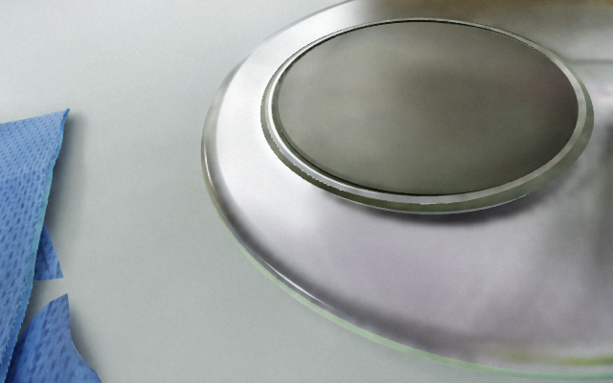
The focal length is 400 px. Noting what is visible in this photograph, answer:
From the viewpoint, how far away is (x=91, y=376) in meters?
0.105

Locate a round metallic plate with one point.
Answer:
(445, 78)

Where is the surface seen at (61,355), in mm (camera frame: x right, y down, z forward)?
(-66, 44, 107)

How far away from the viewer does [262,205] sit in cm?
13.1

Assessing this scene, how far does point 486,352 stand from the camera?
0.093 metres

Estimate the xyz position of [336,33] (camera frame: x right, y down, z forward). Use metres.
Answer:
(0.015, -0.080, 0.203)

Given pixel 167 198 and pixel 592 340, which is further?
pixel 167 198

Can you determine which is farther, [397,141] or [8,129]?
[8,129]

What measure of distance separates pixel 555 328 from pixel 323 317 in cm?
5.7

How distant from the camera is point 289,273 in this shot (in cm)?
11.2

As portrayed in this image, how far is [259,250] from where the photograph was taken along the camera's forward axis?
0.119 meters

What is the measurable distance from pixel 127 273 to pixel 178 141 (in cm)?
6.4

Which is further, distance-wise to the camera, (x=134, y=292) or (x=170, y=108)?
(x=170, y=108)

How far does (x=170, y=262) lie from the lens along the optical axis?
0.128 meters

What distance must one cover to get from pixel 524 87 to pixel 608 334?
0.318ft

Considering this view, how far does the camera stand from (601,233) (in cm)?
11.4

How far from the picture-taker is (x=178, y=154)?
164 millimetres

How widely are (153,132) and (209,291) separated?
0.290 feet
